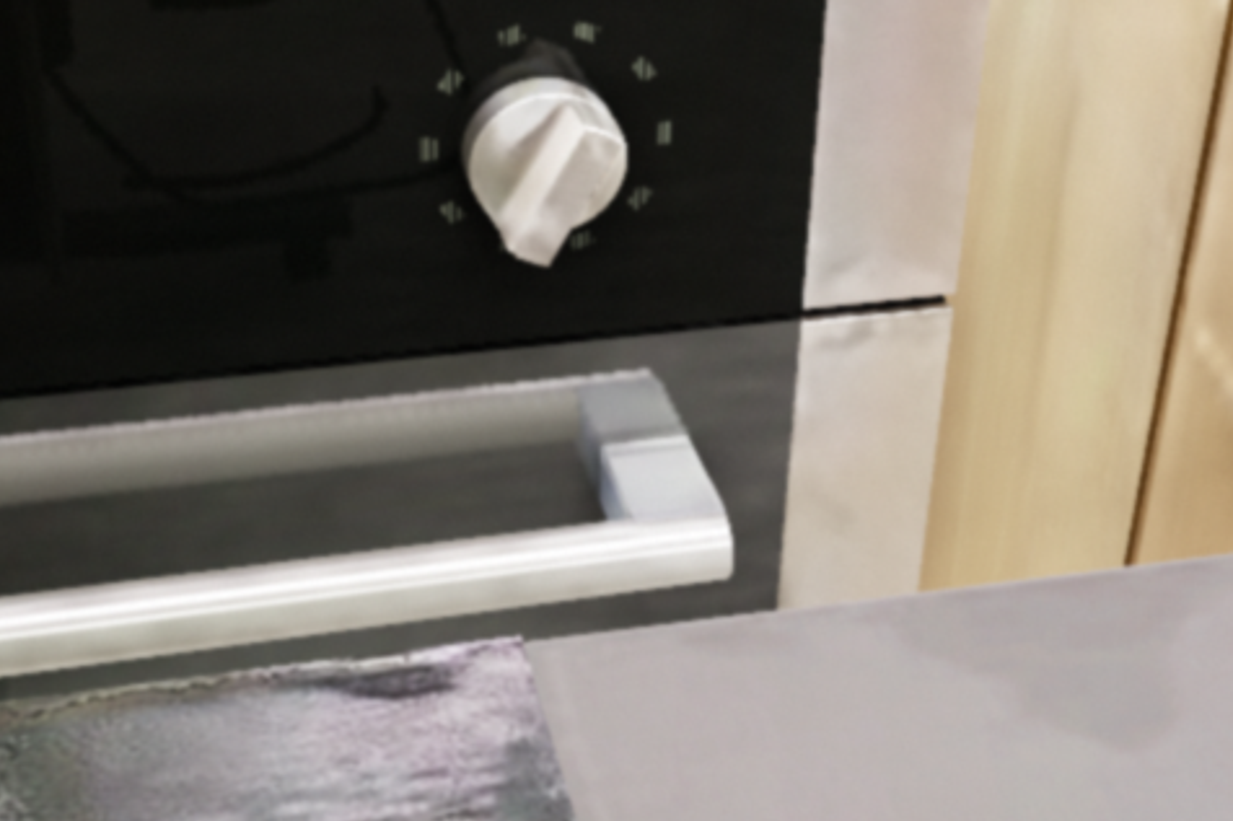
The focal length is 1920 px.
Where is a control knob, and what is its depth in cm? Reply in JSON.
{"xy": [578, 159], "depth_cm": 43.7}
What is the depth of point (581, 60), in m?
0.46
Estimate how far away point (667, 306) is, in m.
0.50
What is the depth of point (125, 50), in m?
0.43
